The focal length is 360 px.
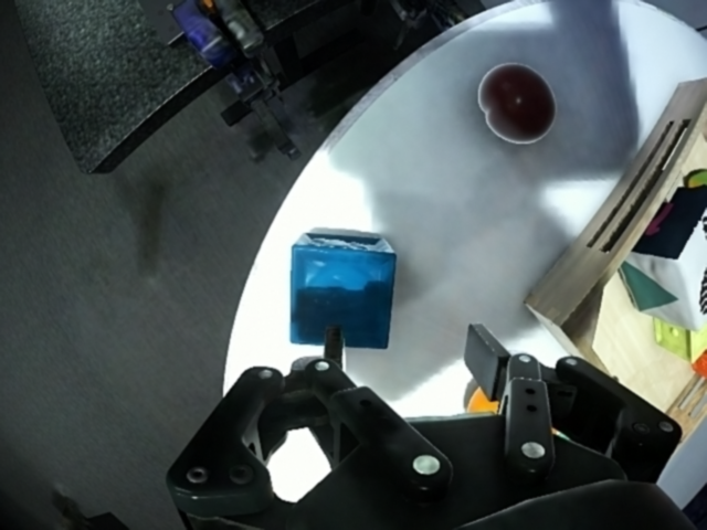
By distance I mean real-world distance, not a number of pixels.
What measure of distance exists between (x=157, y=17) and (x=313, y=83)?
3.384 feet

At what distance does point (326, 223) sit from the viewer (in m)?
0.231

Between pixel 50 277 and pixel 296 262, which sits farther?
pixel 50 277

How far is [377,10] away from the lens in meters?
1.114

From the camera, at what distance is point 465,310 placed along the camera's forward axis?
0.248 meters

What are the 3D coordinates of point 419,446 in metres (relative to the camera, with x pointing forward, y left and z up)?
(0.071, -0.015, -0.040)

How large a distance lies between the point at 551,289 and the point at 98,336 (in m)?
1.773

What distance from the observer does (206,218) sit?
1.265 meters

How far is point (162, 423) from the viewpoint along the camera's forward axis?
146.4 centimetres

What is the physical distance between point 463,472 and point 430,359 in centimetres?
18.9

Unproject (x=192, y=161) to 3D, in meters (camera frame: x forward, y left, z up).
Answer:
(1.215, 0.606, 0.390)

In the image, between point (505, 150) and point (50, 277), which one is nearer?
point (505, 150)

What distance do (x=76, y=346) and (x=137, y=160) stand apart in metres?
0.975

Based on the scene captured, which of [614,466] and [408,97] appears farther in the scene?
[408,97]

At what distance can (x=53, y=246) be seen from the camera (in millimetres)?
1251

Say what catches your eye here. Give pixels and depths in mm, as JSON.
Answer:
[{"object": "dark red plum", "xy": [528, 94], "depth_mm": 169}, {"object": "blue block", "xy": [338, 272], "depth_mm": 186}]

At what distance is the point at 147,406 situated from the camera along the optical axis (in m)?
1.441

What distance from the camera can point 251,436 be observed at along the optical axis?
86mm
